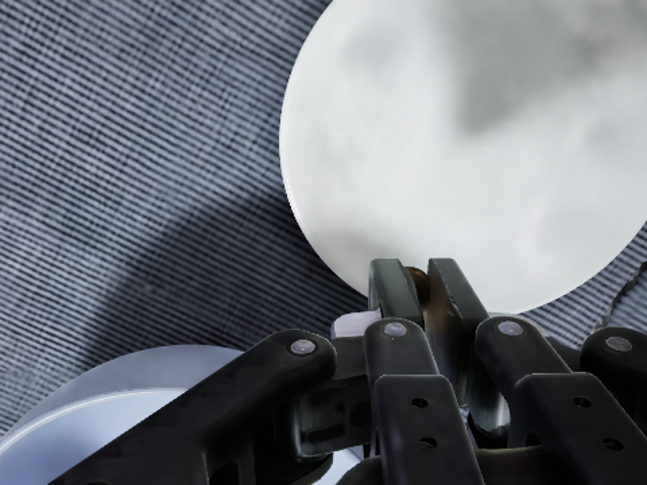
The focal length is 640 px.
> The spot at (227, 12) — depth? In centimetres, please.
Roughly 21.6 centimetres.
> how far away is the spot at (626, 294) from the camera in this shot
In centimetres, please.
Roughly 25.9 centimetres.
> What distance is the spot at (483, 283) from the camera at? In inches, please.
Roughly 9.7 inches.
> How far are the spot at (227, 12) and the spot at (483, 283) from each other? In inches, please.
Roughly 5.4 inches.
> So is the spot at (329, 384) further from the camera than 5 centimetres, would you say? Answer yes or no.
Yes.
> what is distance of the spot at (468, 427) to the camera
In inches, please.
Roughly 5.2 inches.
